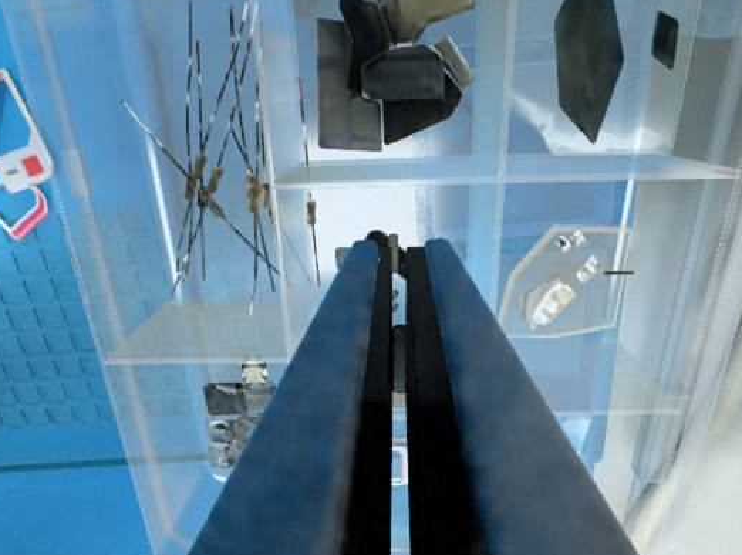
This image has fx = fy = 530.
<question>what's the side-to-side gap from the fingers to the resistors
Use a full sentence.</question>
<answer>The side-to-side move that centers the gripper on the resistors is 0.036 metres left.</answer>
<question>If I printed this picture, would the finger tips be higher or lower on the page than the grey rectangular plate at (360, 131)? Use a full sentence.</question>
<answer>The finger tips are lower in the picture.</answer>
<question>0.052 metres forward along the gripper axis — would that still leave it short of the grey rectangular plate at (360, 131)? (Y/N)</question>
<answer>N</answer>
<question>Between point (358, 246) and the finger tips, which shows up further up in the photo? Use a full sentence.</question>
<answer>Point (358, 246) is further up in the photo.</answer>
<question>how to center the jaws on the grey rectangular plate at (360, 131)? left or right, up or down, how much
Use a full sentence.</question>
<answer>Relative to where the gripper currently aims, the grey rectangular plate at (360, 131) lies 0.009 metres left and 0.030 metres up.</answer>
